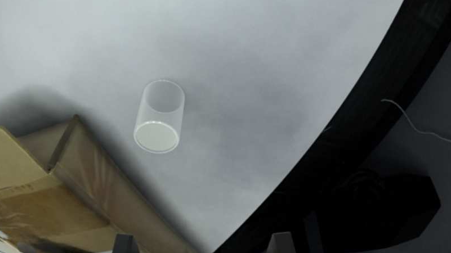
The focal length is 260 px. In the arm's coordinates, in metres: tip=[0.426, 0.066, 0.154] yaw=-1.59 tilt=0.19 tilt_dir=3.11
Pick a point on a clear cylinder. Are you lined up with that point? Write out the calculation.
Clear cylinder: at (153, 105)
Where the gripper would land: (203, 121)
Offset right in the image: about -0.024 m
Offset up in the image: about 0.030 m
Image right, in the arm's axes = (cos(yaw), sin(yaw)) = (cos(-1.59), sin(-1.59)) = (-0.019, -1.000)
Image up, in the arm's axes = (-sin(yaw), cos(yaw)) = (1.000, -0.019)
Move = offset right * image right + offset up * image up = -0.024 * (-0.019, -1.000) + 0.030 * (1.000, -0.019) = (0.030, 0.023) m
Target = tip + move = (0.426, 0.066) + (0.030, 0.023) = (0.456, 0.089) m
Length of the move = sqrt(0.030^2 + 0.023^2) = 0.038 m
Lined up (within 0.02 m)? 0.038 >= 0.02, so no
